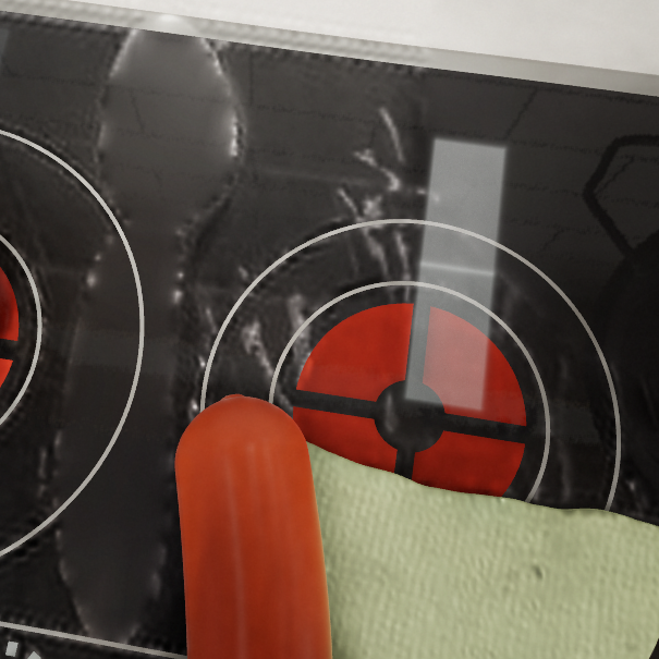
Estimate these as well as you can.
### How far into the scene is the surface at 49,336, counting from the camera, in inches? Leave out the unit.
6.7

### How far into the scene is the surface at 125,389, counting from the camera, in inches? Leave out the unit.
6.7

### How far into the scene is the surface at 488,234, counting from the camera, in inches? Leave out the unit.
7.3

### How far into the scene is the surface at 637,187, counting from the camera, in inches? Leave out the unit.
7.5

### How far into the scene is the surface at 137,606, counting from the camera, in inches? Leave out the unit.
6.3

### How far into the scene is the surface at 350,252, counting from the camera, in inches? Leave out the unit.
7.1

